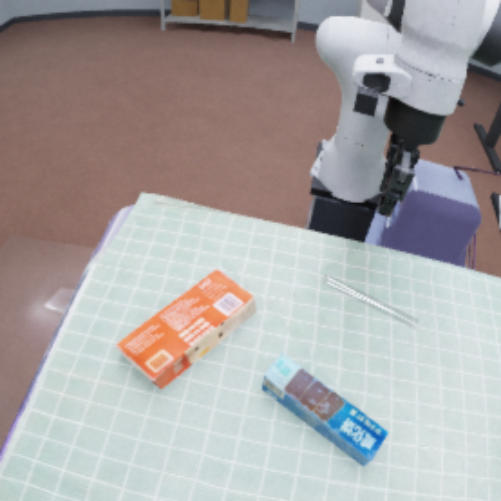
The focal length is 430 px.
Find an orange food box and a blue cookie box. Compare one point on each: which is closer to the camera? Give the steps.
Orange food box: at (169, 339), depth ~ 66.5 cm
Blue cookie box: at (362, 436), depth ~ 56.4 cm
Depths: 56.4 < 66.5
Answer: blue cookie box
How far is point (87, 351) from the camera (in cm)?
70.4
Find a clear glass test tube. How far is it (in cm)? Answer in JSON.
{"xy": [369, 302], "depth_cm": 73.3}
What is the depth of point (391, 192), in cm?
49.4
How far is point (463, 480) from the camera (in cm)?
55.4
